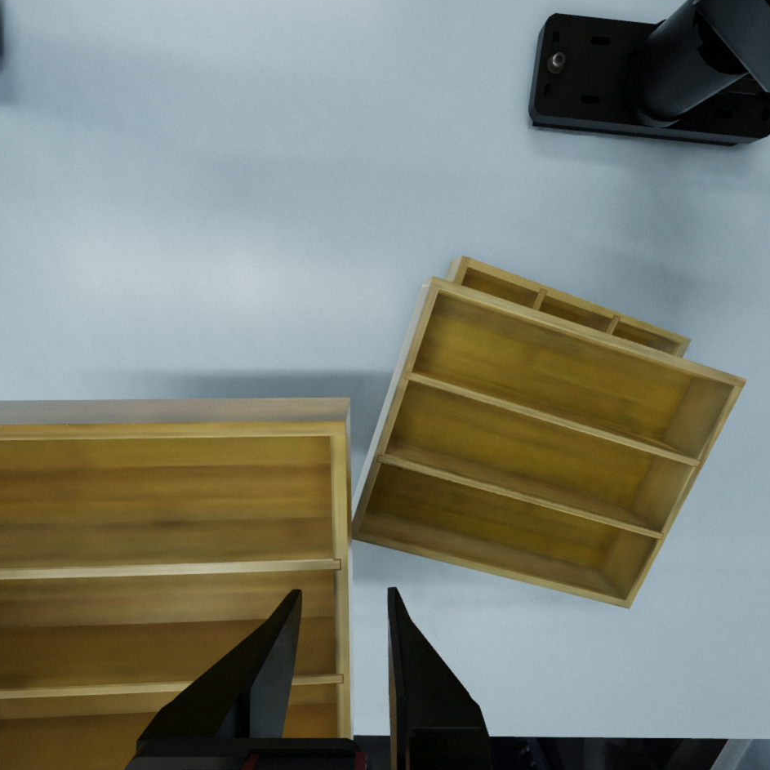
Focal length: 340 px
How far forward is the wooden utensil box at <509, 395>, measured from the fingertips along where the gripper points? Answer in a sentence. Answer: The approach-axis offset between the TCP and the wooden utensil box at <509, 395> is 104 mm.
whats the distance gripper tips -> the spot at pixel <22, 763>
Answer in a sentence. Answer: Right now, the spot at pixel <22, 763> is 211 mm from the gripper tips.
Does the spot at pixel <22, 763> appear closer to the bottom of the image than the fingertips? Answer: Yes.
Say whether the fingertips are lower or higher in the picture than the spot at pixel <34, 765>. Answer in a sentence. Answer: In the picture, the fingertips appear higher than the spot at pixel <34, 765>.
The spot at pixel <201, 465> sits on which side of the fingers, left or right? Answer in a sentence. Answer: Relative to the gripper, the spot at pixel <201, 465> is on the left.
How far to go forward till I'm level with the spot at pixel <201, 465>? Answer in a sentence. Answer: Projected onto the approach axis, the distance from the fingertips to the spot at pixel <201, 465> comes to 11 mm.
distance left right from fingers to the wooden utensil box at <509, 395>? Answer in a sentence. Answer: Measured left/right from the fingertips, the wooden utensil box at <509, 395> sits 124 mm right.
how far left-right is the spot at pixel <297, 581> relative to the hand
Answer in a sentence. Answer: The lateral offset of the spot at pixel <297, 581> from the gripper fingertips is 33 mm left.
